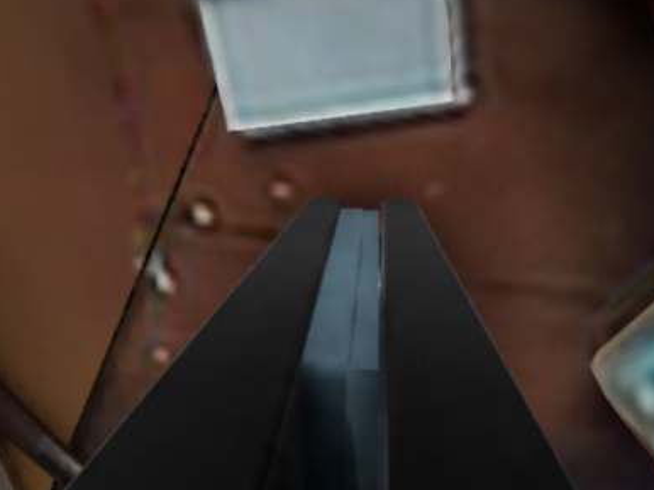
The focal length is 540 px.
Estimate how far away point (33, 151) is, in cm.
6.7
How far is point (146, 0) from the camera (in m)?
0.061
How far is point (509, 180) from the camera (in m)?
0.070
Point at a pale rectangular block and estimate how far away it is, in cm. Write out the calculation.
Position in the image: (338, 9)
Endpoints: (210, 51), (447, 17)
Size in the image = sqrt((447 - 210)**2 + (51 - 17)**2) = 239 px
Actual size ~ 2.7 cm
Depth = focal length * actual size / size in the image = 540 * 2.7 / 239 = 6.1 cm
